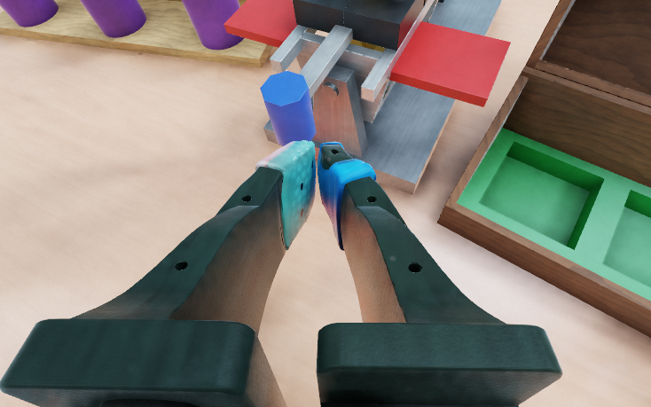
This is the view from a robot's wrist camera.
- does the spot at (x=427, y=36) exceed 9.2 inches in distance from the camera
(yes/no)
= No.
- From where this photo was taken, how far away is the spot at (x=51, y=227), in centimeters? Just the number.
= 20.1
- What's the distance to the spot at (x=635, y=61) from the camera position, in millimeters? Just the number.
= 158
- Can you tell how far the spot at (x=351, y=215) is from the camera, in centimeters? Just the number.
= 8.5
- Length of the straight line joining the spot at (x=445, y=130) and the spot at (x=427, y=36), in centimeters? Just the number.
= 7.0
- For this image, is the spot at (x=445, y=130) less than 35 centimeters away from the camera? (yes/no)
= Yes.
